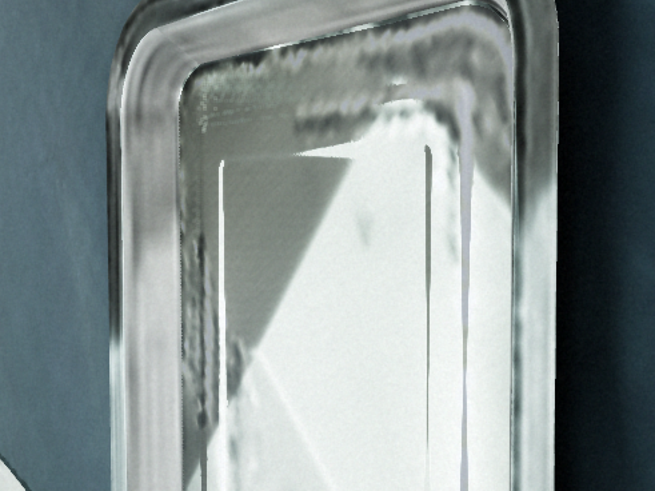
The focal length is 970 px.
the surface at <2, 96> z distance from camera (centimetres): 44.9
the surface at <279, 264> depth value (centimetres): 26.3
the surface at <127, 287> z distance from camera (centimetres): 31.1
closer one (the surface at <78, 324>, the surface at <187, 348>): surface at <187, 348>
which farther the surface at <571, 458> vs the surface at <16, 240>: surface at <16, 240>
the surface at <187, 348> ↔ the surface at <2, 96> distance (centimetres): 19.9
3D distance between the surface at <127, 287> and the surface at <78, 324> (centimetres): 8.3
